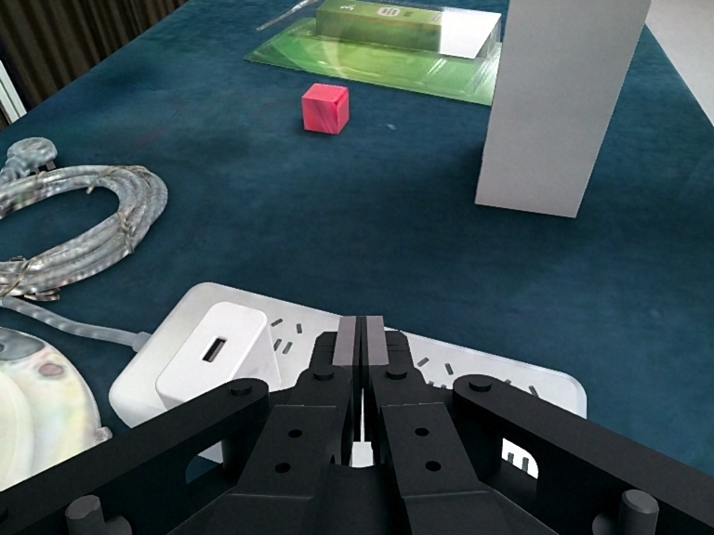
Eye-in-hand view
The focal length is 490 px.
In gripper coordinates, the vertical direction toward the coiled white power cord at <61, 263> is down.
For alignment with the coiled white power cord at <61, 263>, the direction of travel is left.
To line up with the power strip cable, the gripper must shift left.
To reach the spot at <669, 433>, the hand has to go right.
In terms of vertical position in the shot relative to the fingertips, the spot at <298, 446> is further down.
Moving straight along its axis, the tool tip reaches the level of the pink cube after 358 millimetres.
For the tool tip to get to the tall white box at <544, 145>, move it 132 millimetres right, 56 millimetres up and 231 millimetres forward.
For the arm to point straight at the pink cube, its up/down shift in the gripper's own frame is 86 millimetres up.
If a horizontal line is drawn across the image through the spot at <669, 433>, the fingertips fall above it.
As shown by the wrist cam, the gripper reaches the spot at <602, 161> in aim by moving up.
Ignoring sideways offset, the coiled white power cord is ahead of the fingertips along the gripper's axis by 179 millimetres.
